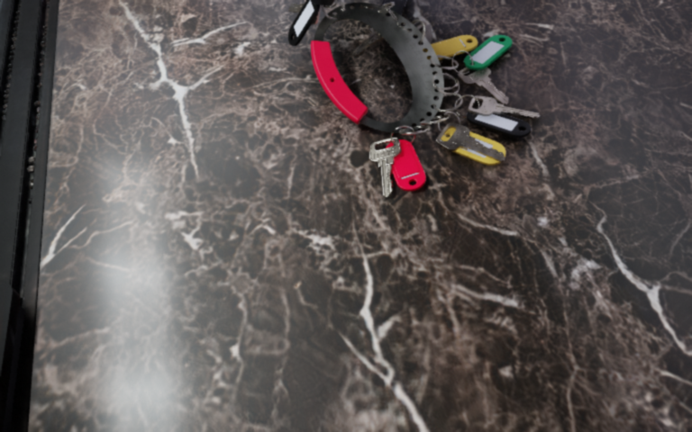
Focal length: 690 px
* **the keyring located at 416,76 depth from viewpoint:** 541 millimetres.
* **d_depth(pixel 423,54, pixel 669,264):** 124 millimetres.
* **distance camera to pixel 70,370:** 435 millimetres.
* **depth at pixel 363,373:** 408 millimetres.
* **pixel 481,162 depth:** 492 millimetres.
* **far object pixel 347,174 vs pixel 368,392:** Pixel 347,174.
